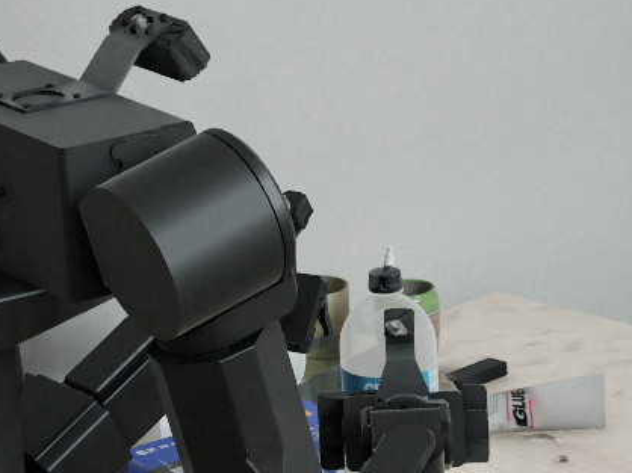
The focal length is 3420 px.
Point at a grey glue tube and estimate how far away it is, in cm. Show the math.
Position in the image: (567, 399)
Opposite edges: (545, 382), (547, 430)
Size in the image = √((547 - 545)² + (430 - 382)²) = 48 px
Real size ≈ 4.8 cm
Depth = focal length × real size / size in the image = 3420 × 4.8 / 48 = 342.0 cm
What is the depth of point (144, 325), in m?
2.432
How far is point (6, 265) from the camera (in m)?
2.540
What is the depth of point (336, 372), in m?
3.393
